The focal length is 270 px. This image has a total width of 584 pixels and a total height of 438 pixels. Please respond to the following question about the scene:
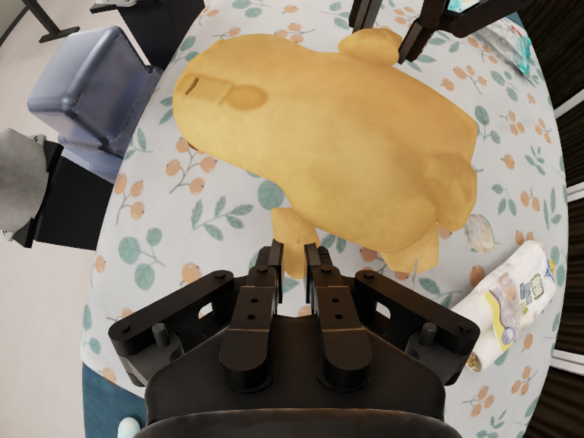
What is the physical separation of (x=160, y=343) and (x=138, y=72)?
59.5cm

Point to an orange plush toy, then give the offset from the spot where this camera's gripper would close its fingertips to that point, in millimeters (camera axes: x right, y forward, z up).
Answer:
[344,106], offset (26, -27, 80)

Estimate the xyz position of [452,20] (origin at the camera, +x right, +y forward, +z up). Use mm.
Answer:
(94, 110, 117)

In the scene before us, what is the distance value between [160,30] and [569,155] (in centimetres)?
133.5

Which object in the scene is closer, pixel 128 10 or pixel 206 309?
pixel 206 309

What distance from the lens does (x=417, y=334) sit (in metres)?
0.084

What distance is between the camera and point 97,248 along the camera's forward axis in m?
0.286

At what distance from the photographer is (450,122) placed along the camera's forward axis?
0.135m

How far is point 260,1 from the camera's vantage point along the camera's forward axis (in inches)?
14.39

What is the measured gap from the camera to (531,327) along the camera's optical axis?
26.9 cm

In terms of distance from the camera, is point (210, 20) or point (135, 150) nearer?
point (135, 150)

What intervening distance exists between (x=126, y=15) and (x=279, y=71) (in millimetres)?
597

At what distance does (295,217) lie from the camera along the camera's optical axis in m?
0.153

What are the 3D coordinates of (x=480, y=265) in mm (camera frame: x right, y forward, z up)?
(242, 287, -60)

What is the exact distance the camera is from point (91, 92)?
1.157 ft

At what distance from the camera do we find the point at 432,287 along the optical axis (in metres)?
0.282

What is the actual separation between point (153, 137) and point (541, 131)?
25.29 inches

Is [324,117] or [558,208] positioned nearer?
[324,117]
